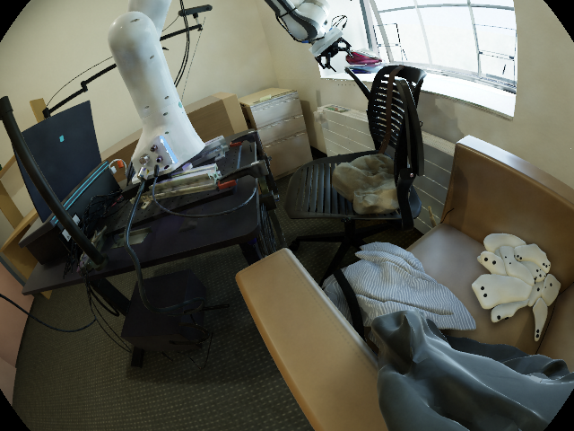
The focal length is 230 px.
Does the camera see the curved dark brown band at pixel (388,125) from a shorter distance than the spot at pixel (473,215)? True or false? False
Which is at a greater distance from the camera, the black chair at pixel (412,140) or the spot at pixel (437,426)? black chair at pixel (412,140)
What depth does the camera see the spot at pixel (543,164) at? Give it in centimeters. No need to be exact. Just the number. 39
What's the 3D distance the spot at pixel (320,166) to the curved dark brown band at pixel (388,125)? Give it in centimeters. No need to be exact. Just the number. 36
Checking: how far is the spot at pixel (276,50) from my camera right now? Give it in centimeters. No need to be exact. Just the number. 169
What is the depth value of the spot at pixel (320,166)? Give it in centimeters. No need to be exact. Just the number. 101
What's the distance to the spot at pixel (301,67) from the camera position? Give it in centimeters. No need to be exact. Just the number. 150
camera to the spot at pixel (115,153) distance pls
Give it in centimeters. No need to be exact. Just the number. 112
